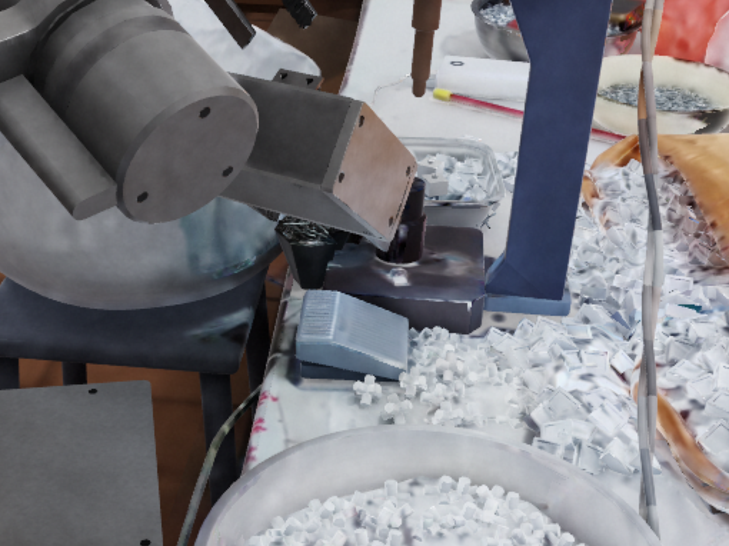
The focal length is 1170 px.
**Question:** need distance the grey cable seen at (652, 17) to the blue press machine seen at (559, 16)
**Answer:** About 0.075 metres

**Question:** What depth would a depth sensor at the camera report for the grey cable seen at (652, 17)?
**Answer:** About 0.750 metres

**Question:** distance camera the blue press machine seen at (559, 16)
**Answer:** About 0.805 metres

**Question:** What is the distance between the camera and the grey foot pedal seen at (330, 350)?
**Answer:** About 0.802 metres

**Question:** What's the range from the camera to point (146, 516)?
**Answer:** About 1.033 metres

